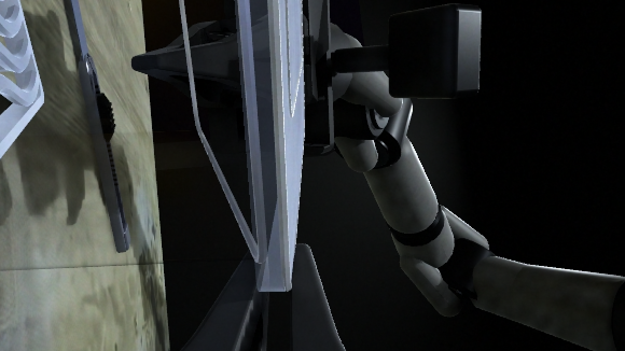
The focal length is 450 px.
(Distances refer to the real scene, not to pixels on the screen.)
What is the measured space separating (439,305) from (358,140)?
0.979 feet

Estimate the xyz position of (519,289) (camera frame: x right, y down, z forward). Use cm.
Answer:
(22.9, 12.5, 49.1)

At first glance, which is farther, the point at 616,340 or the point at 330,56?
the point at 616,340

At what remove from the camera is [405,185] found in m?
0.429

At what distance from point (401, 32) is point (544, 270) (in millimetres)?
386

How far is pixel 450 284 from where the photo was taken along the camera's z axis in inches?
21.22

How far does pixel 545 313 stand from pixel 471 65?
14.40 inches

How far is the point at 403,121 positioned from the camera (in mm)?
381

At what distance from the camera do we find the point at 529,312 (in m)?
0.480

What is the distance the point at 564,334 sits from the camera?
455 mm

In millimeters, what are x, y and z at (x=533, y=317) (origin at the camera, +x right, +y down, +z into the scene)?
(237, 152, 477)

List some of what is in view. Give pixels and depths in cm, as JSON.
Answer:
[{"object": "translucent plastic lid", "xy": [259, 51], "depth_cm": 6.5}]

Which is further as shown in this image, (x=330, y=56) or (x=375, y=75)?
(x=375, y=75)

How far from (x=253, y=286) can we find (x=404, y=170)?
13.64 inches

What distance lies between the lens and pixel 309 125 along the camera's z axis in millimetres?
252

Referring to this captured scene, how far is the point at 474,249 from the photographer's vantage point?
548mm

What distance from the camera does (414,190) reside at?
0.438m

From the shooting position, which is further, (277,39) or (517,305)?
(517,305)
